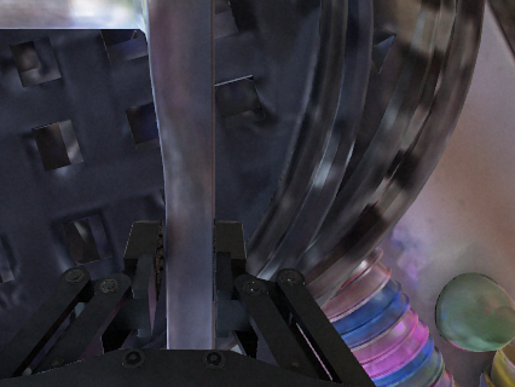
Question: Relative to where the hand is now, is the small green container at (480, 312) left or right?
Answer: right

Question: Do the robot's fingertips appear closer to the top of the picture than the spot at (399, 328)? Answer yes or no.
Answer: yes

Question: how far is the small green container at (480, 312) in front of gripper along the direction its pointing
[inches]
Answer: 4.1 in

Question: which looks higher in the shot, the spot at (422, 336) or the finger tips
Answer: the finger tips

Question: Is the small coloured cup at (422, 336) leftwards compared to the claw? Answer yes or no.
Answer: no

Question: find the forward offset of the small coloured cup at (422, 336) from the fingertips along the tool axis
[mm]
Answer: 70 mm

